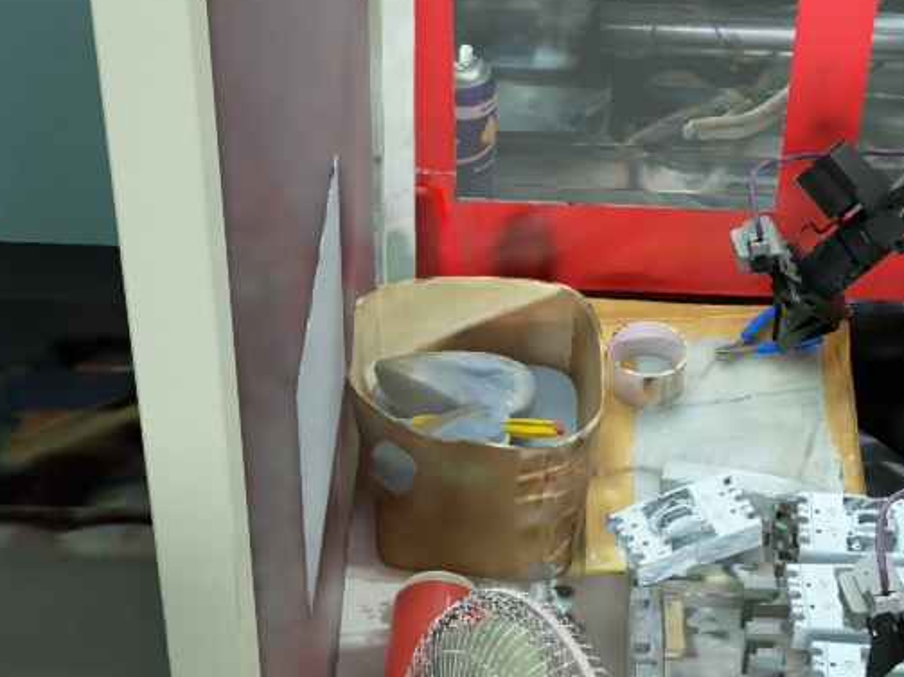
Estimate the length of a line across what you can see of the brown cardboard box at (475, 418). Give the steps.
True size ~ 29.9 cm
Edges: (475, 276), (475, 575)
Apparent size = 575 - 276 = 299 px
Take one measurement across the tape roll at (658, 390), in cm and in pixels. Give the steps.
True size ~ 10.1 cm
Edges: (646, 321), (646, 409)
Apparent size = 409 - 321 = 88 px
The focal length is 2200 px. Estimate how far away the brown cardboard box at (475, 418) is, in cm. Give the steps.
Depth = focal length * true size / apparent size = 2200 * 29.9 / 299 = 220.0 cm
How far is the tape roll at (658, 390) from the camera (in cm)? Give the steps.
Depth = focal length * true size / apparent size = 2200 * 10.1 / 88 = 252.5 cm
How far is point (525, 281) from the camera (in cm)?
222.8
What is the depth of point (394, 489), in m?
2.109
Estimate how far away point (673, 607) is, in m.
2.100
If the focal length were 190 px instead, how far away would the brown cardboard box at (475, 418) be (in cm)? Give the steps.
Depth = focal length * true size / apparent size = 190 * 29.9 / 299 = 19.0 cm
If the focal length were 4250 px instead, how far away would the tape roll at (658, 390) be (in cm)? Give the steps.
Depth = focal length * true size / apparent size = 4250 * 10.1 / 88 = 487.8 cm
